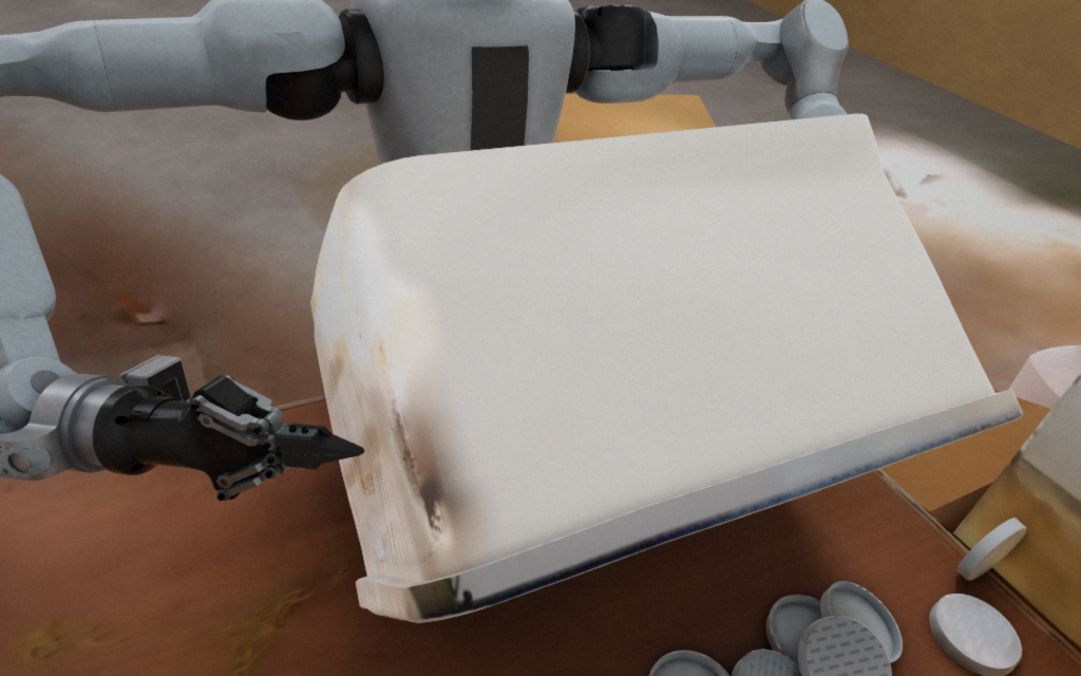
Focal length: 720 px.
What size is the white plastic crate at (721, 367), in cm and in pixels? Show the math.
True size ≈ 54.4 cm
Edges: (330, 422), (908, 218)
Size in the image = √((908 − 330)² + (422 − 218)²) = 613 px
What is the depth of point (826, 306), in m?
0.585
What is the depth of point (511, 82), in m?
0.826
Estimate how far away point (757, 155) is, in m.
0.607
